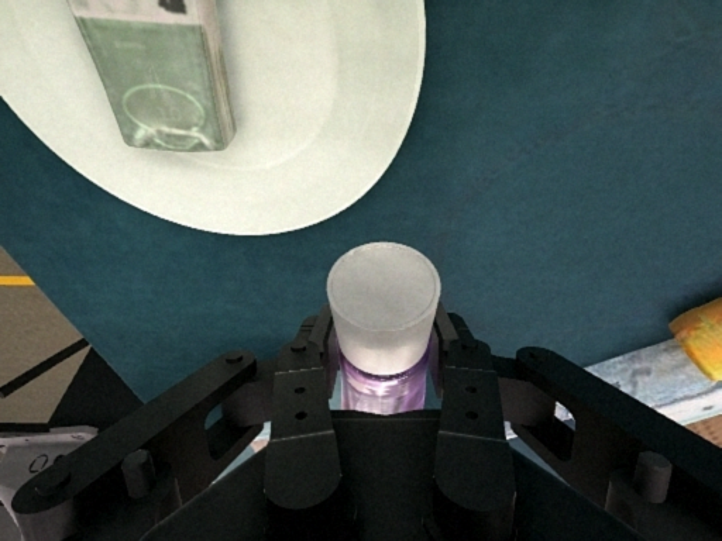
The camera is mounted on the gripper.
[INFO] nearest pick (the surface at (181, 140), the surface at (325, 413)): the surface at (325, 413)
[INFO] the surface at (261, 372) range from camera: 11.2 centimeters
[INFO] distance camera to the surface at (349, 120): 20.6 centimeters
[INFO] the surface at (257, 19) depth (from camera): 17.5 centimeters
